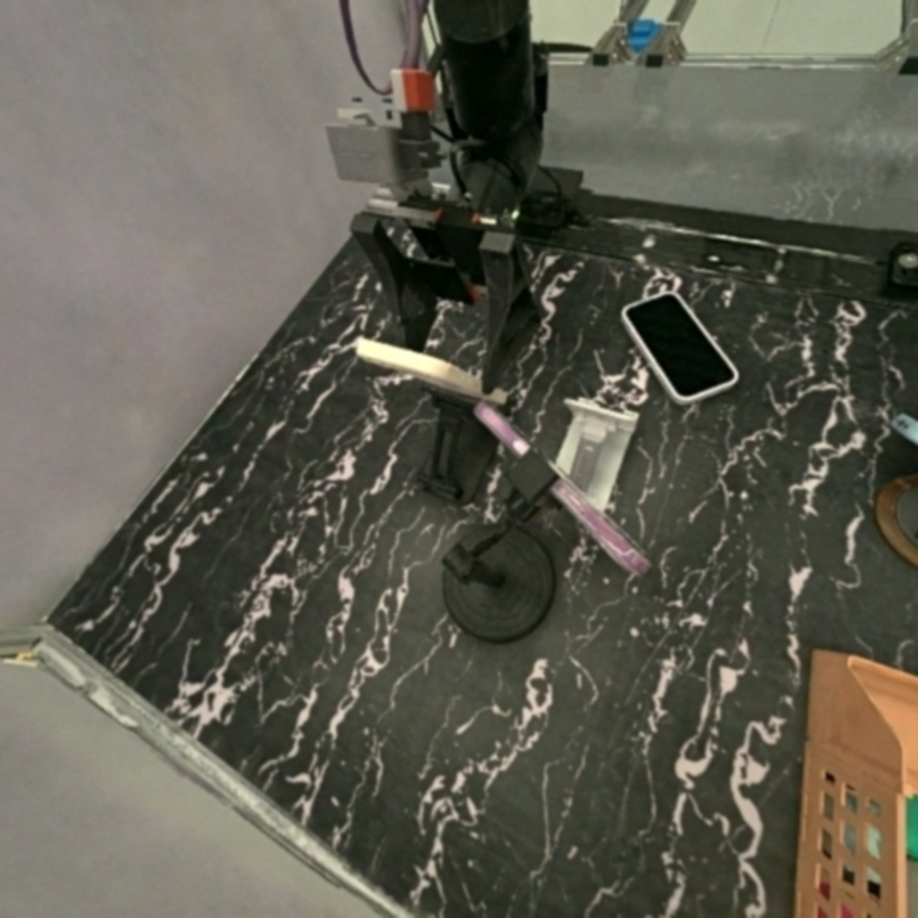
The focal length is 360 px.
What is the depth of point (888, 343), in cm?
40.2
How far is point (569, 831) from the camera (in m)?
0.28
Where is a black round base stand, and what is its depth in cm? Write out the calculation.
Position in the image: (507, 608)
Opposite edges: (477, 525), (556, 583)
Size in the image = √((556 - 477)² + (583 - 525)²) = 98 px
True size ≈ 9.5 cm
Distance = focal length · true size / size in the image = 360 · 9.5 / 98 = 34.9 cm
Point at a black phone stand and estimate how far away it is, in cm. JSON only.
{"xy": [453, 456], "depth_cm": 36.8}
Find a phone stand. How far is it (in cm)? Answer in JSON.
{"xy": [906, 510], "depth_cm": 32.6}
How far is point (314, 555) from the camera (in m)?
0.40
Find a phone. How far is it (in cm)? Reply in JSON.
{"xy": [408, 365], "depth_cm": 24.3}
